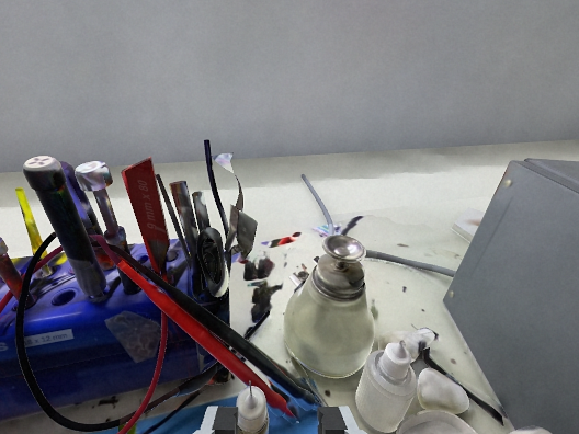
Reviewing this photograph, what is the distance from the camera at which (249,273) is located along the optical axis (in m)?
0.338

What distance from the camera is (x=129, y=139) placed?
1.897ft

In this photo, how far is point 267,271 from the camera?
1.131 ft

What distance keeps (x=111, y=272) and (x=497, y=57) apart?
1090 mm

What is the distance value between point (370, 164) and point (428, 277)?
42.1 cm

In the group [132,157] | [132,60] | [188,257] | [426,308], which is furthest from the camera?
[132,157]

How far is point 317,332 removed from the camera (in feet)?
0.747

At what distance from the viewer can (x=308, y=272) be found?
35.1 centimetres

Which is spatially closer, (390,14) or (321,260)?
(321,260)

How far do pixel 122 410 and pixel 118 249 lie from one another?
5.44 inches

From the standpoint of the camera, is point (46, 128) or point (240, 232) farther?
point (46, 128)

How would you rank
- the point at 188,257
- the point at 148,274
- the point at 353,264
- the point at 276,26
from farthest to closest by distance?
the point at 276,26 > the point at 353,264 > the point at 188,257 > the point at 148,274

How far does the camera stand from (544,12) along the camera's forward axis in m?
0.778

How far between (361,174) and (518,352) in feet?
1.573

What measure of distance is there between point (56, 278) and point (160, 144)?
0.505m

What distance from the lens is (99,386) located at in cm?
19.8

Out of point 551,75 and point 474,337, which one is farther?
point 551,75

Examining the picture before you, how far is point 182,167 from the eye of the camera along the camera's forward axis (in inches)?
24.44

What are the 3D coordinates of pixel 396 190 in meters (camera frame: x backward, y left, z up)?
(-0.592, -0.225, 0.063)

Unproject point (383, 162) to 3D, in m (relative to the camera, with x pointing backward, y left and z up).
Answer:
(-0.743, -0.250, 0.155)

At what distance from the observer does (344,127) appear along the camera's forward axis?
0.755m

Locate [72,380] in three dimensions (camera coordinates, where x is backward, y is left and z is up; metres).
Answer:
(-0.187, 0.158, -0.117)

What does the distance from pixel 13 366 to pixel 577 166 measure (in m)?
0.421
